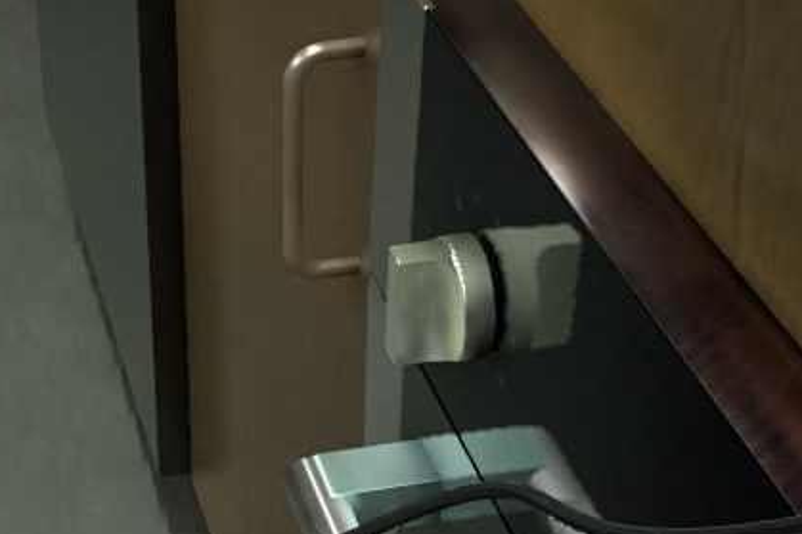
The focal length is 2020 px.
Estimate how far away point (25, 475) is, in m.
1.679
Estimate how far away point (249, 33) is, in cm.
103.2
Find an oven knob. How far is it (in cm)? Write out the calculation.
Position in the image: (427, 311)
Edges: (437, 237), (445, 361)
Span in the image = √((445 − 437)² + (361 − 237)²) = 124 px
Real span ≈ 3.7 cm
Depth = focal length × real span ÷ span in the image = 2020 × 3.7 ÷ 124 = 60.3 cm
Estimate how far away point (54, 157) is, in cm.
211.0
